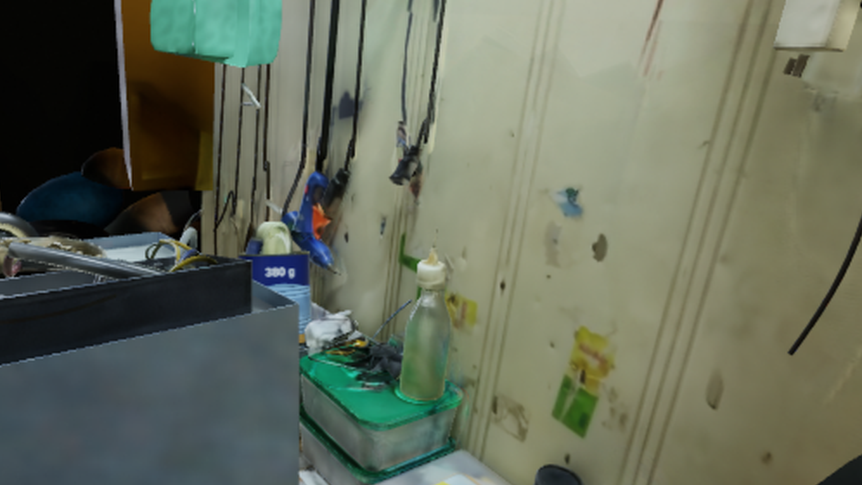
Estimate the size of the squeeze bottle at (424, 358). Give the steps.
True span ≈ 13.3 cm
Edge pixels: (420, 401), (432, 291)
Apparent span = √((432 - 420)² + (401 - 291)²) = 111 px
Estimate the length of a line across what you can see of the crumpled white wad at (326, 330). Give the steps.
True span ≈ 7.7 cm
Edge pixels: (304, 336), (358, 323)
Apparent span = √((358 - 304)² + (336 - 323)²) = 56 px
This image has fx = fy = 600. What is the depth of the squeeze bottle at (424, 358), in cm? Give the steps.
Depth = focal length · true span / apparent span = 600 · 13.3 / 111 = 71.9 cm
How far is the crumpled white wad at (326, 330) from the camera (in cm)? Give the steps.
Depth = focal length · true span / apparent span = 600 · 7.7 / 56 = 82.5 cm
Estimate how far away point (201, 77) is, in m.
1.246
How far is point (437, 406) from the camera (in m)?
0.698
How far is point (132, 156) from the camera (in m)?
1.247
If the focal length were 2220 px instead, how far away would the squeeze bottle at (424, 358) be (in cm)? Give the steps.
Depth = focal length · true span / apparent span = 2220 · 13.3 / 111 = 266.0 cm
